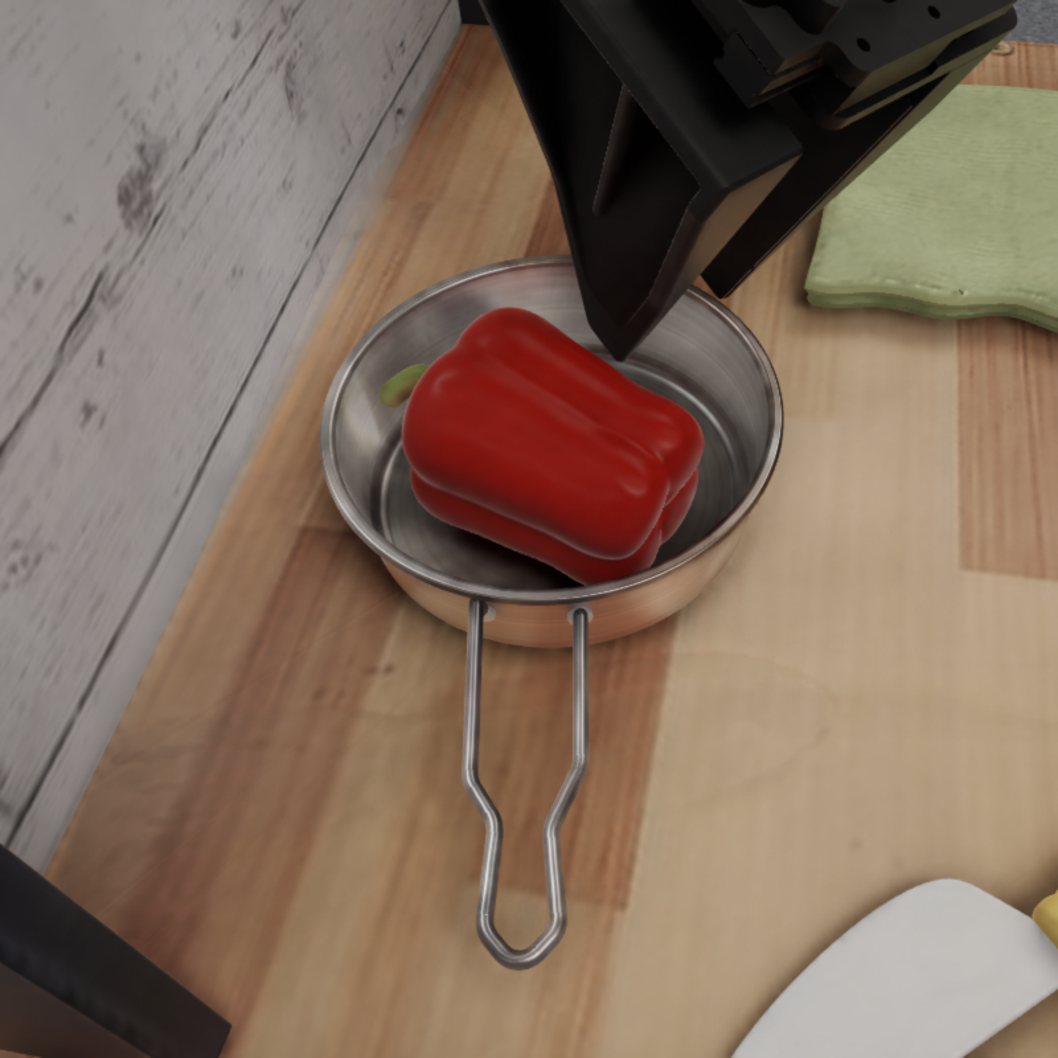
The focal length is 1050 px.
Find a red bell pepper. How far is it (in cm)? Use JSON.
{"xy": [577, 450], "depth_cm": 20.1}
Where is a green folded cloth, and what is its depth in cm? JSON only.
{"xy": [1021, 199], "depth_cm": 28.9}
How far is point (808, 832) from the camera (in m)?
0.198
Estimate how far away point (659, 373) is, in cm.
26.7
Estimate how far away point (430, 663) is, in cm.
22.2
